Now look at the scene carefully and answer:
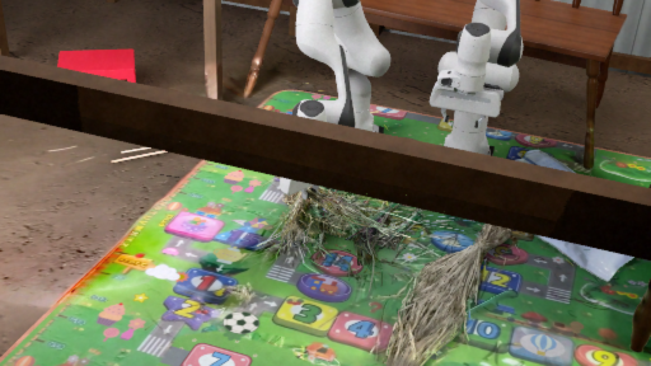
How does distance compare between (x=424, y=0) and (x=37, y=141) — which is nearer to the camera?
(x=37, y=141)

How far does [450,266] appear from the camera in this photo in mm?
2432

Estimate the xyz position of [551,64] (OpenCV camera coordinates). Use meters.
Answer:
(0.993, -0.523, 3.847)

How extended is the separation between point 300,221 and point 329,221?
0.09 meters

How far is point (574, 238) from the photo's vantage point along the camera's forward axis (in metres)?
0.87

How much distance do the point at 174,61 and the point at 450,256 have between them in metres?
1.70

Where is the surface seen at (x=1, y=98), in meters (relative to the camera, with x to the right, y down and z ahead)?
(-0.386, -0.101, 1.042)

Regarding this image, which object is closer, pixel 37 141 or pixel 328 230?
pixel 328 230

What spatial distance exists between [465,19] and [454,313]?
1.26 metres

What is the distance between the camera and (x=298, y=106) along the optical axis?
2.51 metres

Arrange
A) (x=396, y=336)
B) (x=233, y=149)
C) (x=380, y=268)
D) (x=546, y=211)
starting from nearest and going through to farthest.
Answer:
(x=546, y=211) → (x=233, y=149) → (x=396, y=336) → (x=380, y=268)

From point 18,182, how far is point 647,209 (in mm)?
2325

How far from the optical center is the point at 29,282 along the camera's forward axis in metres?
2.34

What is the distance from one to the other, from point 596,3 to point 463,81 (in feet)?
5.09

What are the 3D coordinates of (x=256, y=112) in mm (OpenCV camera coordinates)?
(-76, -77, 958)

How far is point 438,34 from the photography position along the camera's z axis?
3117mm

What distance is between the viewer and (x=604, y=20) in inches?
125.15

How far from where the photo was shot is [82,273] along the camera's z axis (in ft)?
7.82

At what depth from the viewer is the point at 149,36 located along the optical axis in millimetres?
3886

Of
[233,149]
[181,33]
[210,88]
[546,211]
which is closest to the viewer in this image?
[546,211]

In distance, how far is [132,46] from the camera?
377.6 cm

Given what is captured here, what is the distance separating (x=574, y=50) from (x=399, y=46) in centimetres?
114.6

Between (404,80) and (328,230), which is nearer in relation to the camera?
(328,230)
